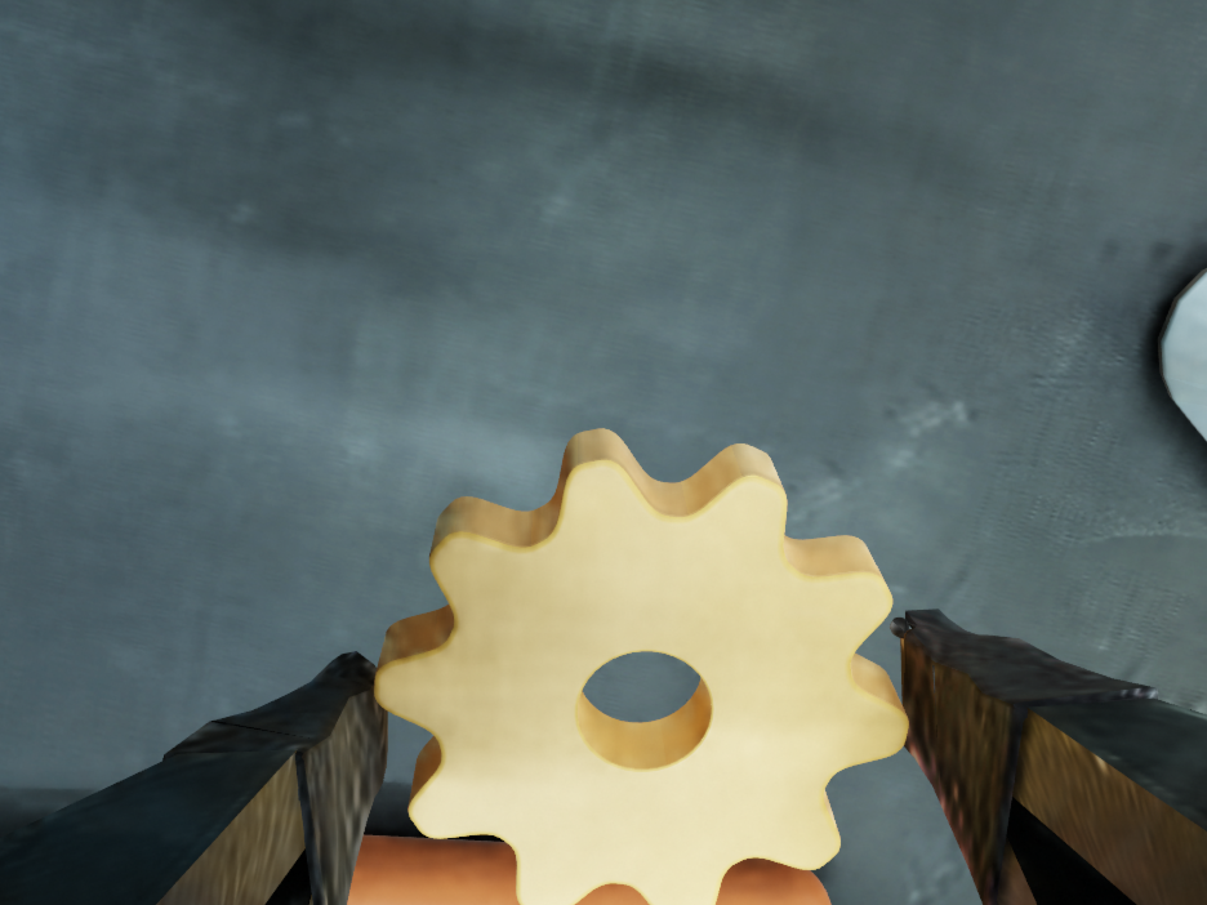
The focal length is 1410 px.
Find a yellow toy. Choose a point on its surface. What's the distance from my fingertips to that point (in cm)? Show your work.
Where the fingertips would meet: pixel (639, 659), depth ≈ 15.2 cm
Yellow toy: pixel (748, 754), depth ≈ 14.4 cm
Forward = object depth - fingertip depth = 14.4 - 15.2 = -0.8 cm
Right of the fingertips ≈ 1.1 cm
Down from the fingertips ≈ 0.9 cm
Distance = √(forward² + right² + down²) = √((-0.8)² + 1.1² + 0.9²) = 1.6 cm
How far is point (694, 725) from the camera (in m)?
0.15
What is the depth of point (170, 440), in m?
0.20
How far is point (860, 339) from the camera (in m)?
0.19
